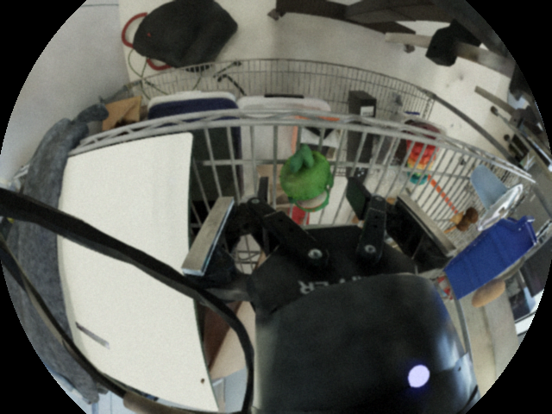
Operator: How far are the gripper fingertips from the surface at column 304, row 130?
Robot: approx. 42.1 centimetres
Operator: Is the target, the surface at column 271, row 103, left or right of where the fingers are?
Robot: left
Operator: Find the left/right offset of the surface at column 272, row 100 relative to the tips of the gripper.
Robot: 3.7 centimetres to the left
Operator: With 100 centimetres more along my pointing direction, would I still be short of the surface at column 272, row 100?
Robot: no
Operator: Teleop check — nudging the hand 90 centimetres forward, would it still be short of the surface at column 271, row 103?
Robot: no
